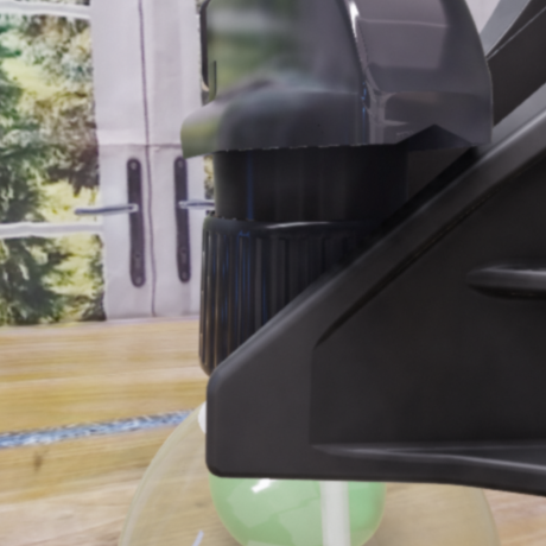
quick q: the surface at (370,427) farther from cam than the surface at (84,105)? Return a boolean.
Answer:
false
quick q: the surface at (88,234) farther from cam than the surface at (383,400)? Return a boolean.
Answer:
true
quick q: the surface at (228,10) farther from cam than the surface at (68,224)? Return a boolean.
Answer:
false
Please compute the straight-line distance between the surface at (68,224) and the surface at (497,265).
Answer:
598 mm
